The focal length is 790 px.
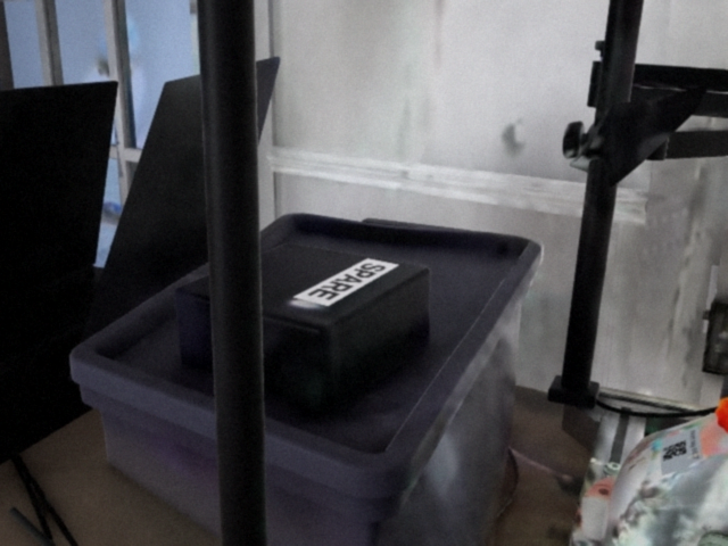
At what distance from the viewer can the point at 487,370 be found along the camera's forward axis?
0.655m

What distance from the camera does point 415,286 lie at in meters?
0.538

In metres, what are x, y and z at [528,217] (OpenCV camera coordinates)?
(0.275, -0.092, 1.315)

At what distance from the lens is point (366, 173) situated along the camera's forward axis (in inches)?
58.63

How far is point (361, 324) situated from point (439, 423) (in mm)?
80

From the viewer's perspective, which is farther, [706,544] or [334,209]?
[334,209]

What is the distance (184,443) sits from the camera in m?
0.463

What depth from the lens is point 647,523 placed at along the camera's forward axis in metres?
0.481

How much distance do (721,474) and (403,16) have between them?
1095mm

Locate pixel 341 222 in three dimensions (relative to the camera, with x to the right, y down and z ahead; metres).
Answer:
(-0.024, -0.055, 0.851)

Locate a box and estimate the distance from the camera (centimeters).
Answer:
[308,361], 46.4 centimeters

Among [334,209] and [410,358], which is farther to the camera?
[334,209]

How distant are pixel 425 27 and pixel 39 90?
2.606ft

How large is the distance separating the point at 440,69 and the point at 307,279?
920 millimetres

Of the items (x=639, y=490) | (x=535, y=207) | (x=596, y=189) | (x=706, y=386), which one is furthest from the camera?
(x=535, y=207)

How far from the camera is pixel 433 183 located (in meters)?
1.403

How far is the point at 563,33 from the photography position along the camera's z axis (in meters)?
1.214

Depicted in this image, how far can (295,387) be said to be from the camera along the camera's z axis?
0.476 metres
